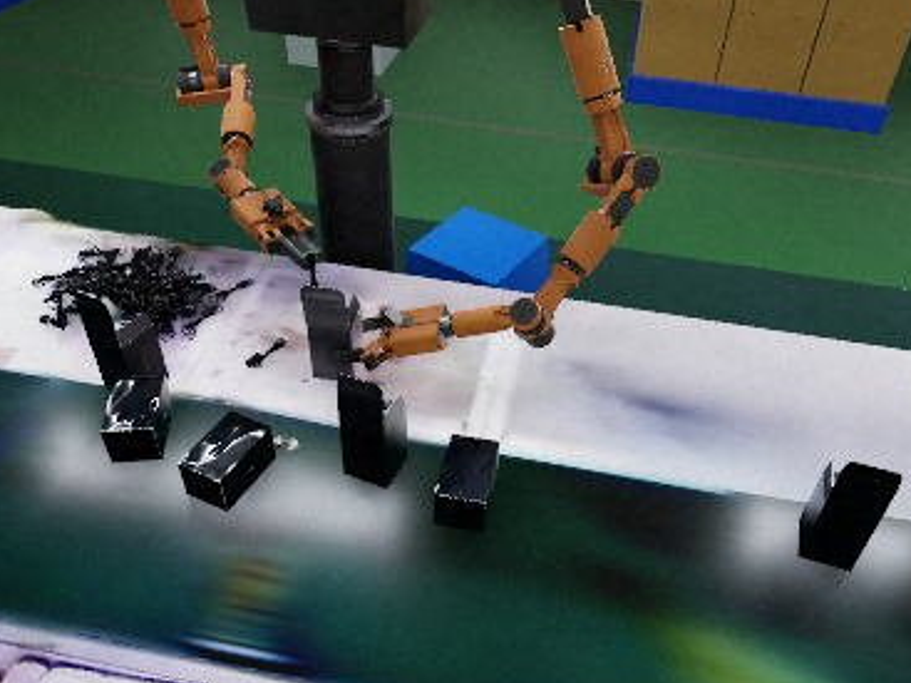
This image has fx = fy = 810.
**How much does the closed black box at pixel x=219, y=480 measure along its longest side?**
It's about 139 mm long.

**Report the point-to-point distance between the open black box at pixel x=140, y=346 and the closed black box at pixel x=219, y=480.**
Somewhere around 296 mm.

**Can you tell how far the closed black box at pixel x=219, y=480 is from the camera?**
1102 mm from the camera.

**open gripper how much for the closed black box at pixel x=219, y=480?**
Just about 96 mm.

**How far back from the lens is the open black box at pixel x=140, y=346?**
I'd estimate 1255 mm.

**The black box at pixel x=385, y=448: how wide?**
95 mm, roughly.

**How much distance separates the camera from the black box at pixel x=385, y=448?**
Somewhere near 1138 mm.

